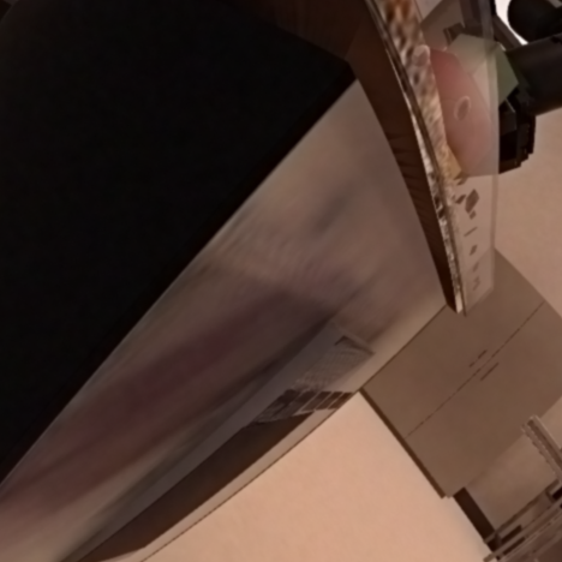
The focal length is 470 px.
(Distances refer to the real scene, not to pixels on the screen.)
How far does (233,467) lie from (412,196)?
21.1cm

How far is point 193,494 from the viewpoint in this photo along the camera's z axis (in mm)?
291

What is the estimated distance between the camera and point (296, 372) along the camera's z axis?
239mm

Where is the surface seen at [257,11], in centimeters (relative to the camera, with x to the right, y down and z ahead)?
(-0.3, -8.4, 12.9)

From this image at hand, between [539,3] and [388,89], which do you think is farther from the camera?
[539,3]

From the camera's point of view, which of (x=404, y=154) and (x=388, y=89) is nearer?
(x=388, y=89)

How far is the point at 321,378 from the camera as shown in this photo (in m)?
0.27

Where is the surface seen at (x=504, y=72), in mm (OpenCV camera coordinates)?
(123, -109, 213)

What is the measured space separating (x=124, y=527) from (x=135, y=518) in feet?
0.04

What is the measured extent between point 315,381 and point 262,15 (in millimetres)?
193

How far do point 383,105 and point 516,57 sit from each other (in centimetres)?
27.3

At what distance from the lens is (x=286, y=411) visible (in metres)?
0.27

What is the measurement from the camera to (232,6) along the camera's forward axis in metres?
0.14

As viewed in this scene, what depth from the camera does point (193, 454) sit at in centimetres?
25.1

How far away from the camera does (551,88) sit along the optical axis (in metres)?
0.31

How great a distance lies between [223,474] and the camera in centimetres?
29.9

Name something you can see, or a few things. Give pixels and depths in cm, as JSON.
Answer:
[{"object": "dark flat panel", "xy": [256, 428], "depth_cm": 25.7}]
